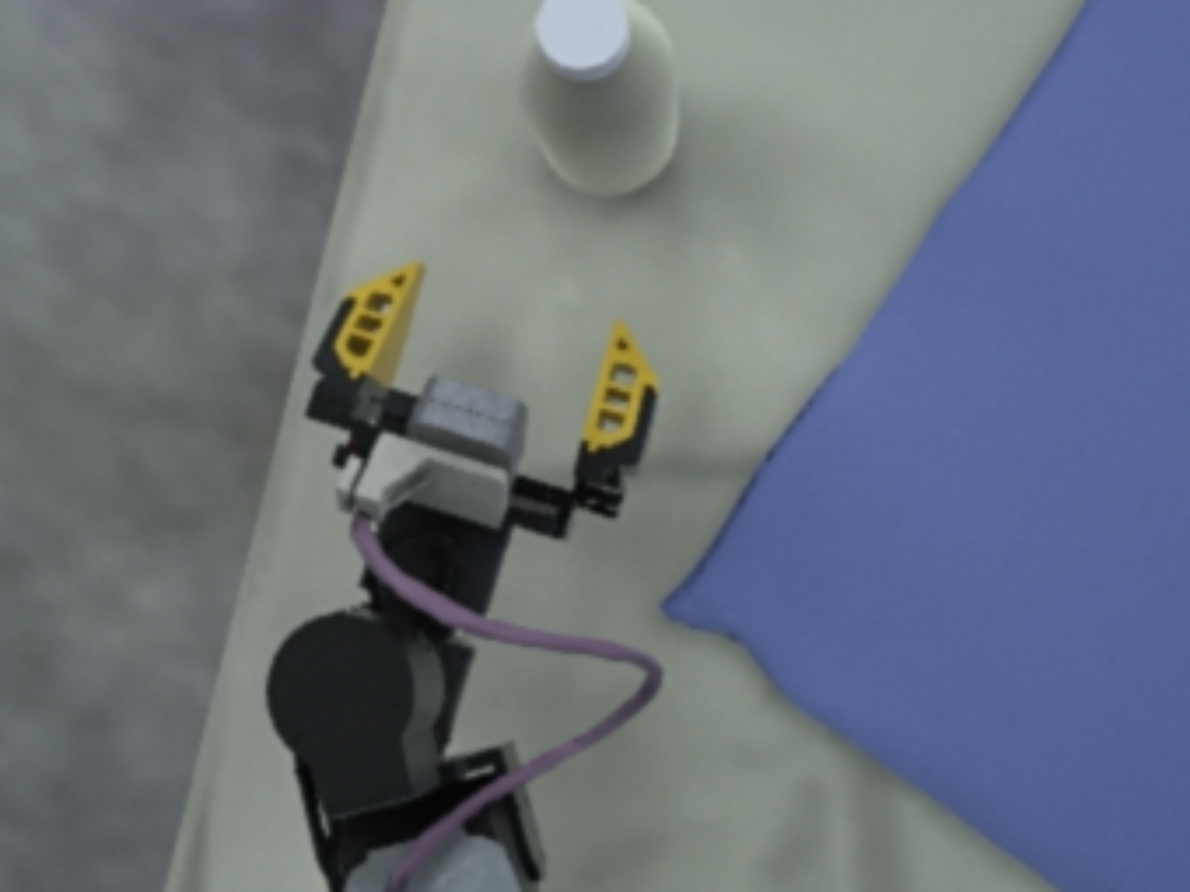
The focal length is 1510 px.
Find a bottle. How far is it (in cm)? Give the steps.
Location: (607, 89)
Edges: (514, 89), (674, 89)
Span in the image = 674 − 514 = 160 px
Real span ≈ 6.6 cm
Distance from the camera = focal length × real span ÷ span in the image = 1510 × 6.6 ÷ 160 = 62.3 cm
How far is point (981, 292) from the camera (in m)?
0.713
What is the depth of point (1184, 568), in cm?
68.3
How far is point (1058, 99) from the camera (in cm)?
71.5
